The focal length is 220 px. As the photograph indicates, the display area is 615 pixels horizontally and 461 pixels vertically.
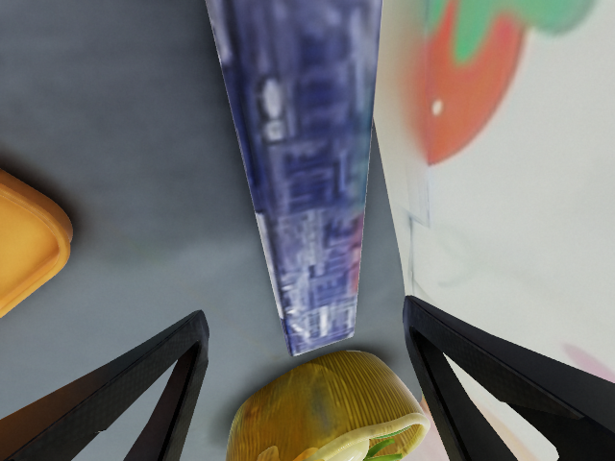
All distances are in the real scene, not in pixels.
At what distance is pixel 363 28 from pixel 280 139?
58 millimetres

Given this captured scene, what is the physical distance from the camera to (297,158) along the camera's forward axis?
0.115 meters

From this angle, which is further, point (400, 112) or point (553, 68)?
point (400, 112)

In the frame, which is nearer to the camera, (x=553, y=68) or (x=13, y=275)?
(x=553, y=68)

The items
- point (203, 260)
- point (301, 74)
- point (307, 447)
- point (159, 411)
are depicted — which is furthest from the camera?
point (307, 447)

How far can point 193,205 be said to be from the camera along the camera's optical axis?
0.139 metres

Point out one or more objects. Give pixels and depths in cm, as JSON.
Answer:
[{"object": "blue snack box", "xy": [272, 50], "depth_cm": 8.9}]

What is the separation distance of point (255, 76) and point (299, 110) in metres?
0.023

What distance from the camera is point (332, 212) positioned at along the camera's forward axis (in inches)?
5.45

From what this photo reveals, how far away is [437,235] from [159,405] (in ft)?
0.759

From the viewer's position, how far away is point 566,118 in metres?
0.089

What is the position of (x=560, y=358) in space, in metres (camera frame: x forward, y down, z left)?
(0.145, 0.084, -0.166)

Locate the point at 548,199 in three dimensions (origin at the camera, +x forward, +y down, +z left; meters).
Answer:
(0.110, -0.016, -0.120)

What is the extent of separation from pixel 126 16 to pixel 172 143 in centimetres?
5.0

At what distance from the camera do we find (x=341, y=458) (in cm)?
24.0

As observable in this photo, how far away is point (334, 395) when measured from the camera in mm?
233

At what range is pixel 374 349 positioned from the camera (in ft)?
1.032

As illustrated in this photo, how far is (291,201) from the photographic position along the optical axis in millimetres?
126
